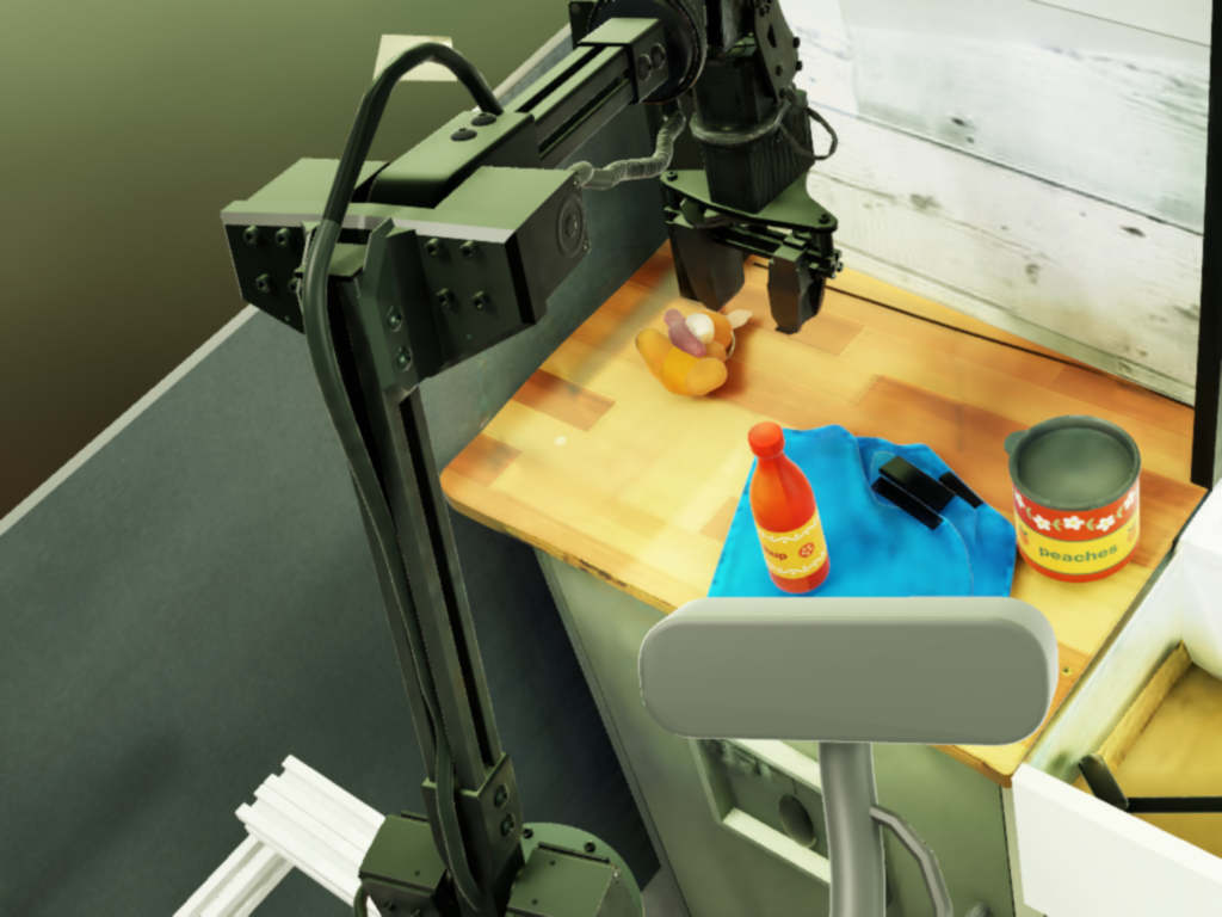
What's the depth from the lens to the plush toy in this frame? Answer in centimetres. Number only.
100.0

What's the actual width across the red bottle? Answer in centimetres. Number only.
3.1

